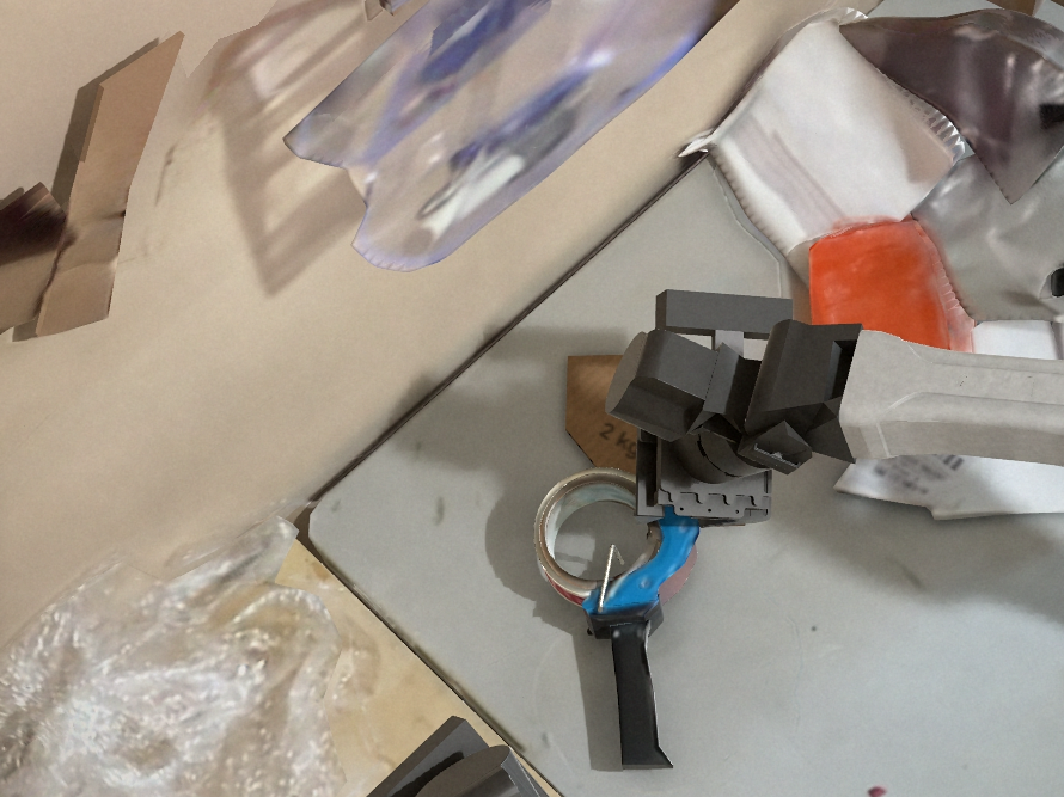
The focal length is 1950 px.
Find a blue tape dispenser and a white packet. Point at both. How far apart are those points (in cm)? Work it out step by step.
Blue tape dispenser: pixel (615, 613), depth: about 140.1 cm
White packet: pixel (848, 147), depth: about 156.9 cm
Gap in the image plane: about 40.9 cm
Depth gap = 156.9 - 140.1 = 16.8 cm
Distance = sqrt(gap in the image plane^2 + depth gap^2) = sqrt(40.9^2 + 16.8^2) = 44.2 cm
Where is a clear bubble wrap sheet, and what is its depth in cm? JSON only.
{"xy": [197, 688], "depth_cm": 139.1}
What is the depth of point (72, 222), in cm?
105.7
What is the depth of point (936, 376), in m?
1.134
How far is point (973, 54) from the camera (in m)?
1.582
